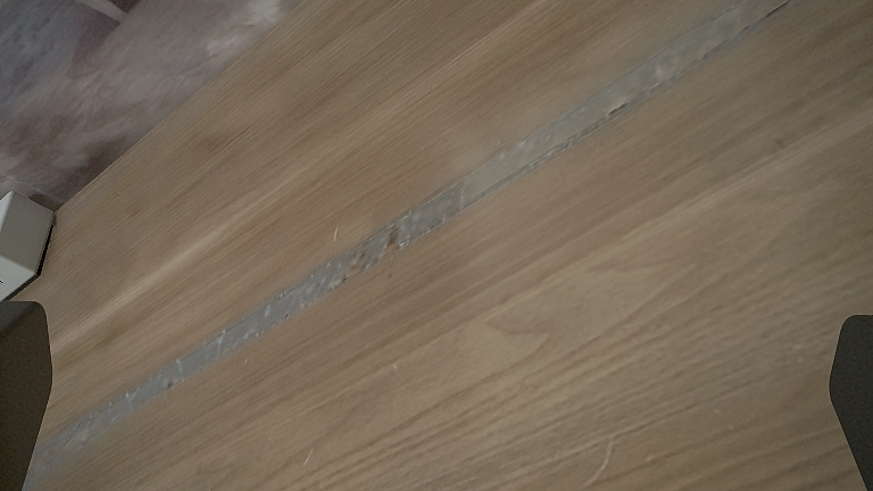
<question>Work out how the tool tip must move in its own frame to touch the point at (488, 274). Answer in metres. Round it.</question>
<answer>0.04 m to the right, 0.14 m down, 0.33 m forward</answer>
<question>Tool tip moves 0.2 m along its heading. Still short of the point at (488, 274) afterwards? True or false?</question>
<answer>True</answer>
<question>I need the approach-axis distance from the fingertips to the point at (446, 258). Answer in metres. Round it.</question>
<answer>Roughly 0.35 m</answer>
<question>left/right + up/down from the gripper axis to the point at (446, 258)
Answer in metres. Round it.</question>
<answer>0.02 m to the right, 0.15 m down</answer>
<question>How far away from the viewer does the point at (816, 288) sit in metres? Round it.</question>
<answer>Roughly 0.35 m</answer>
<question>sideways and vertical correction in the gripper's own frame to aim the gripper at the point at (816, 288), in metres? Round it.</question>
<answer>0.14 m to the right, 0.10 m down</answer>
